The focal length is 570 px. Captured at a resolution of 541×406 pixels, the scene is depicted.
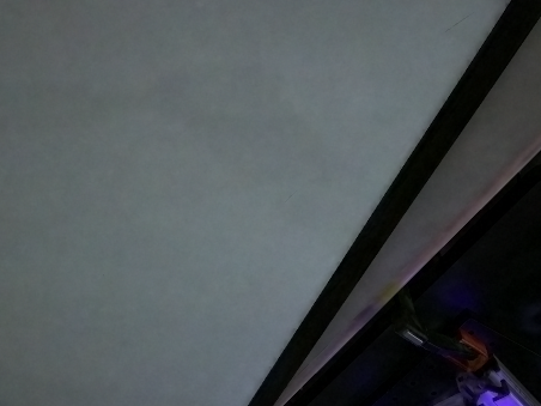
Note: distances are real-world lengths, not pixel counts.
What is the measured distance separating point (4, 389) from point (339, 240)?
31.5 centimetres

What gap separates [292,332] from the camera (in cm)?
45.0

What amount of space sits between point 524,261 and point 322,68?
0.818 ft

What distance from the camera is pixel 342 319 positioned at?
459 mm

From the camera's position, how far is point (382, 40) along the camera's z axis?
327 millimetres

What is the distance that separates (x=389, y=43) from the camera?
328 millimetres

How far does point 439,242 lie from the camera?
0.418 metres

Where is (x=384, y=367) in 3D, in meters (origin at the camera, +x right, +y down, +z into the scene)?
(0.106, 0.152, 0.525)

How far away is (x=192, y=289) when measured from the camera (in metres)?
0.425

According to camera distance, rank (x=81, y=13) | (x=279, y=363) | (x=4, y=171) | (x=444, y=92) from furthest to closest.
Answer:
1. (x=279, y=363)
2. (x=4, y=171)
3. (x=444, y=92)
4. (x=81, y=13)

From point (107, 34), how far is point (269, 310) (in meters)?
0.229

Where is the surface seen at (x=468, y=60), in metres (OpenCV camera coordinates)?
(0.116, -0.084, 0.333)

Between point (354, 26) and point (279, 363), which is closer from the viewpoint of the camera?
point (354, 26)

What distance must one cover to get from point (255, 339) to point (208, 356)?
0.043 metres

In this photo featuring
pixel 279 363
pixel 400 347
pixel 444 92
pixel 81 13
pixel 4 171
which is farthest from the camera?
pixel 400 347

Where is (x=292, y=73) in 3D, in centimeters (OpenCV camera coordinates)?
(1.3, -7.6, 33.8)

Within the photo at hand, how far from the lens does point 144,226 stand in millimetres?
395

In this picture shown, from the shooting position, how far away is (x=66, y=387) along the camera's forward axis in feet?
1.589

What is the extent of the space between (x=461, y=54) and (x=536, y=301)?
25.5 centimetres

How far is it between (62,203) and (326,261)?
0.186m

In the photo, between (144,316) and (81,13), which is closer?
(81,13)

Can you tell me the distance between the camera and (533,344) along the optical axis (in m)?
0.508

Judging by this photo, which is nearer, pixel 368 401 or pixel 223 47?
pixel 223 47
